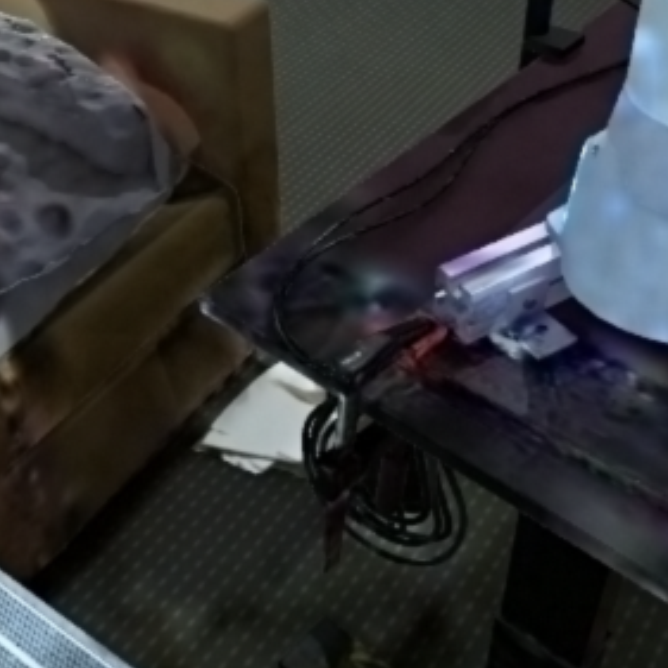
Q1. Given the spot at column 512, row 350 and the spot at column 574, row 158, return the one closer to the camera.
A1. spot at column 512, row 350

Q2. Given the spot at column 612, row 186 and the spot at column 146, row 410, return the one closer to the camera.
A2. spot at column 612, row 186

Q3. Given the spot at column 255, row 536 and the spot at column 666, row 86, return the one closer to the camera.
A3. spot at column 666, row 86

